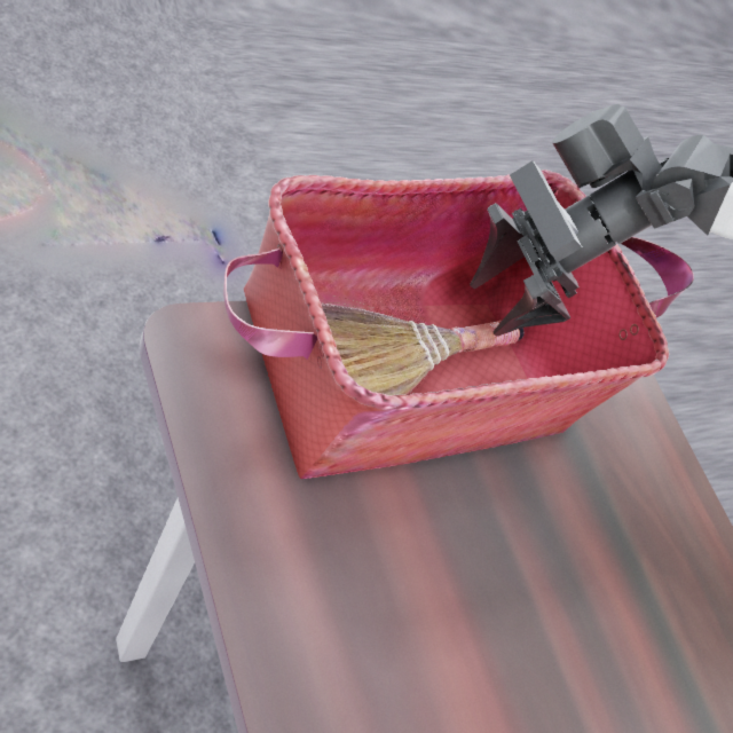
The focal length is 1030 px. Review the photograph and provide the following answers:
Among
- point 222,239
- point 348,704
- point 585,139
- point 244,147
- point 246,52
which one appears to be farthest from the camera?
point 246,52

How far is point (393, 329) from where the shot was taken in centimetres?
111.3

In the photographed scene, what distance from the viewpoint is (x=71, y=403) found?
5.827 ft

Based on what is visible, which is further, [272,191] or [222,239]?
[222,239]

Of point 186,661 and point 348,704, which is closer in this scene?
point 348,704

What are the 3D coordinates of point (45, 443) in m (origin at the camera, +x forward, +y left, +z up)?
(1.718, 0.538, -0.129)

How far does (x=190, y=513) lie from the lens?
939 mm

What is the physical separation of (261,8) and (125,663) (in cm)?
169.2

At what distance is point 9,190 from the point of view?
1987 millimetres

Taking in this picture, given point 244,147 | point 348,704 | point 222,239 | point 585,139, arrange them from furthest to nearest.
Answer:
point 244,147, point 222,239, point 585,139, point 348,704

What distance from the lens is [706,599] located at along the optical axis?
1087 millimetres

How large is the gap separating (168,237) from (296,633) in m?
1.295

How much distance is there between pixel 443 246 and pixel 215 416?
32.0 cm

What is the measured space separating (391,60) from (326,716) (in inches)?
81.67

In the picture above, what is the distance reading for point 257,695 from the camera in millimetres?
866

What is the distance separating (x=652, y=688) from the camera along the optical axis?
1003mm

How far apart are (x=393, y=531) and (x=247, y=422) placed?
17.9cm

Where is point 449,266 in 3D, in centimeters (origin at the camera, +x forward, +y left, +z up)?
(117.2, -9.5, 11.4)

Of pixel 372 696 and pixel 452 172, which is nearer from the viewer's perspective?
pixel 372 696

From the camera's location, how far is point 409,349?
3.615 feet

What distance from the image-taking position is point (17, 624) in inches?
60.59

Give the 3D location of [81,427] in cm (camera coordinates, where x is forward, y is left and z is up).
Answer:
(175.7, 48.7, -10.5)

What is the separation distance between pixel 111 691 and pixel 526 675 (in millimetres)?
801
